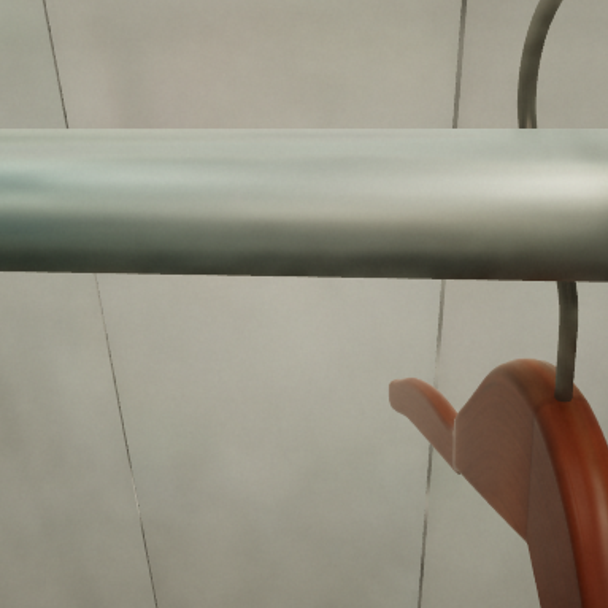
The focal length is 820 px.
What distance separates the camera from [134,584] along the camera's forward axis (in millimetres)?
1326

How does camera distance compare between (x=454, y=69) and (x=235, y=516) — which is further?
(x=235, y=516)

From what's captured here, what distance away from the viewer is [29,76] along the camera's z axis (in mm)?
840

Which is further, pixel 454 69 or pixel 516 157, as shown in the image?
pixel 454 69

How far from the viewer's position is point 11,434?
3.805 ft

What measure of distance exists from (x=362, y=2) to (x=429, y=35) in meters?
0.067

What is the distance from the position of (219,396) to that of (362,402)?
0.606ft

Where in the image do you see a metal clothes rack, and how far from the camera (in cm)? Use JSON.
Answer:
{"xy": [194, 181], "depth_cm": 13.1}

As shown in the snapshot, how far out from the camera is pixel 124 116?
2.779ft

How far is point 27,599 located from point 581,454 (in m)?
1.418

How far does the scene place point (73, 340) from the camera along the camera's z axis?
1.044m

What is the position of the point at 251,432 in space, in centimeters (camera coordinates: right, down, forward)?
(-6.9, 16.8, 108.5)

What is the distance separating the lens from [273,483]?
1136 mm

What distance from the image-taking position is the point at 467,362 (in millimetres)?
955

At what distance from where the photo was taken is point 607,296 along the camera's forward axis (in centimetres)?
89.0

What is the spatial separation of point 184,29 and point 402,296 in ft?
1.199

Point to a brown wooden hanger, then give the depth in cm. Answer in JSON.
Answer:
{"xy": [564, 489], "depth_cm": 16.2}

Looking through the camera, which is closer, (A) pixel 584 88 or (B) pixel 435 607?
(A) pixel 584 88

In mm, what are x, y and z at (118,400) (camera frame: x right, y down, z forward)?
(-249, 129, 1095)
